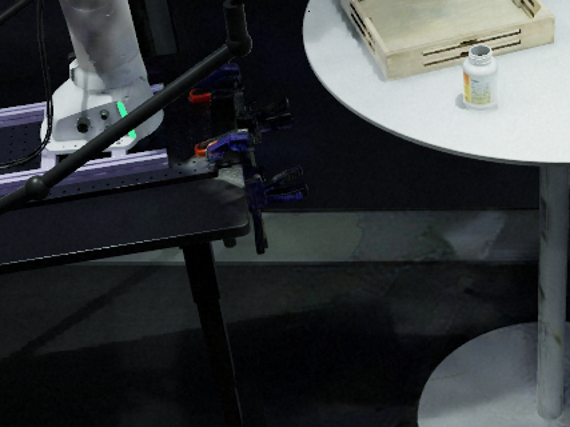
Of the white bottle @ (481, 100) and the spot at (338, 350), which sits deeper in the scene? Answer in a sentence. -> My answer is the spot at (338, 350).
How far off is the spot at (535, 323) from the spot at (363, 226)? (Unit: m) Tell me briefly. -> approx 0.61 m
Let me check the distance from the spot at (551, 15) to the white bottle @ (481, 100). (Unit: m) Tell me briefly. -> Around 0.24 m, point to point.
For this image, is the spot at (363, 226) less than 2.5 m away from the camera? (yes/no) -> no
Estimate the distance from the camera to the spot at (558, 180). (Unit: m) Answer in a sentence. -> The spot at (558, 180) sits about 2.61 m away.
